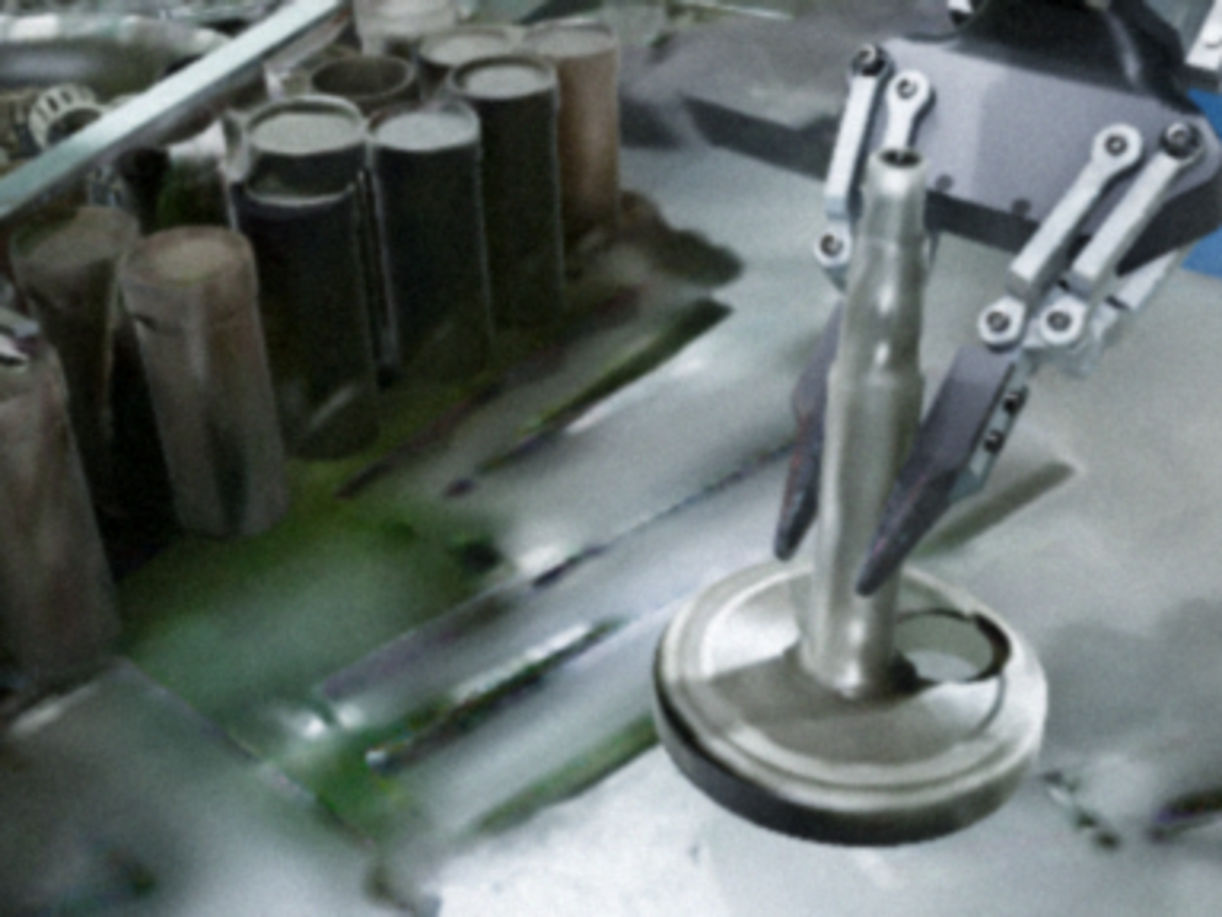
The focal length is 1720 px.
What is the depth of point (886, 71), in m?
0.405
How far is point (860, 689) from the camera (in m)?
0.411
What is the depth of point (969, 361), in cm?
38.0
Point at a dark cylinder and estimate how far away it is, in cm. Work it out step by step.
Position in the image: (278, 160)
Edges: (245, 146), (368, 146)
Apparent size = 368 - 245 = 123 px
Real size ≈ 3.9 cm
Depth = focal length · real size / apparent size = 1720 · 3.9 / 123 = 54.5 cm
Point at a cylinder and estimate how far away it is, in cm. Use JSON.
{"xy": [39, 619], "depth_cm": 49.9}
